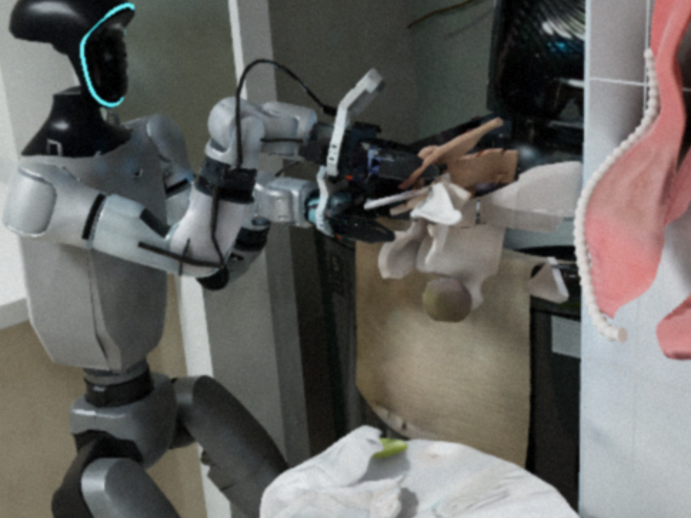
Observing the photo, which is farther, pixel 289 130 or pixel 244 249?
pixel 244 249

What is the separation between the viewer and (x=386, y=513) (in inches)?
42.30

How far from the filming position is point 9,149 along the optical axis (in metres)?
2.078

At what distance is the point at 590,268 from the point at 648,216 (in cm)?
8.8

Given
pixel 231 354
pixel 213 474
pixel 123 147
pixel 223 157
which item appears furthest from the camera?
pixel 231 354

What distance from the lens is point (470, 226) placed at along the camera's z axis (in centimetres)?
121.8

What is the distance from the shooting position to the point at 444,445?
120.3 centimetres

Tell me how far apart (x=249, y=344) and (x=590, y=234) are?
946mm

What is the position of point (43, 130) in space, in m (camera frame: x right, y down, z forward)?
(-0.366, -0.156, 1.279)

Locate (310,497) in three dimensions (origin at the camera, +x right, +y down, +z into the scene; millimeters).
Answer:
(-38, 257, 1121)

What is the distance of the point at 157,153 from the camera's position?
1386 mm

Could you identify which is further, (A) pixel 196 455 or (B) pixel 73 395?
(A) pixel 196 455

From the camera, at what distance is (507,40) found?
1.893 m

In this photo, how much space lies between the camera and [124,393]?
1.402 m

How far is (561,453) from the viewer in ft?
4.779

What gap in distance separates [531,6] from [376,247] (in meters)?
0.587

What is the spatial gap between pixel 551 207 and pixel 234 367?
0.763 metres
